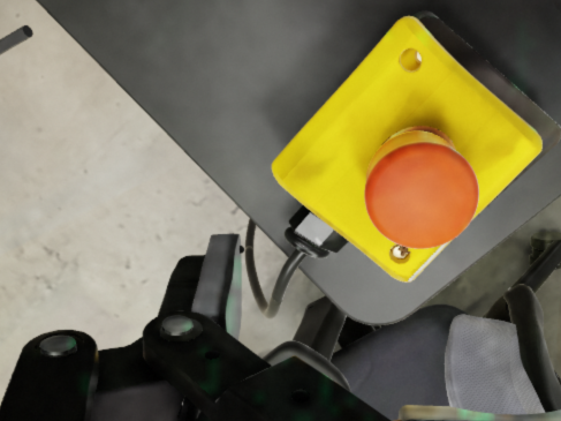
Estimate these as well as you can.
Give the distance from the end effector fingertips to the emergency stop button. Measure in cm. Reply in plain English.

The gap from the gripper tips to the emergency stop button is around 6.1cm.

Looking down from my wrist, is the point at (532,66) off to my left?

No.

Give the up/down error between the gripper's forward axis and the point at (532,66), measured in the wrist camera view. Measure in cm. Reply in plain English.

Looking through the wrist camera, the vertical separation between the gripper's forward line and the point at (532,66) is 1.2cm up.

In the wrist view, how should the gripper be shifted to sit in line with the point at (358,29)? Measure in cm. Reply in plain English.

The horizontal and vertical correction to target the point at (358,29) is 0.2cm to the left and 2.6cm up.

What's the left/right, up/down, in/out move that gets the jaws onto the point at (84,23)? Measure in cm. Reply in plain English.

Measured from the fingertips in the gripper frame, the point at (84,23) lies 12.3cm to the left, 2.7cm up and 17.2cm forward.

How much more forward travel do the fingers need to be level with the point at (532,66)? Measure in cm. Reply in plain English.

In the gripper's forward direction, the gap from the tips to the point at (532,66) measures 16.1cm.

